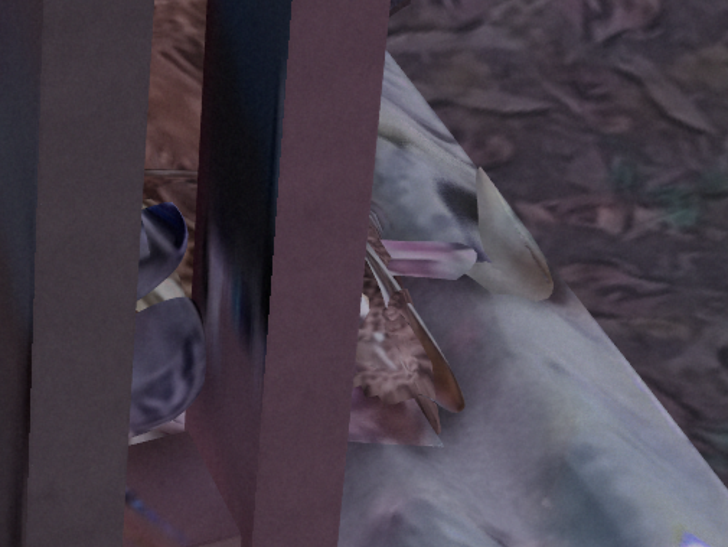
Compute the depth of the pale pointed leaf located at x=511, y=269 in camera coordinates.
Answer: 118.4 centimetres.
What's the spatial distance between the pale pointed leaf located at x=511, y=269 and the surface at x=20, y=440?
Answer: 31.2 centimetres.
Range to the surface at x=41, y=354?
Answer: 89.3 centimetres.
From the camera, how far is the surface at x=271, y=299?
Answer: 92.0 centimetres.
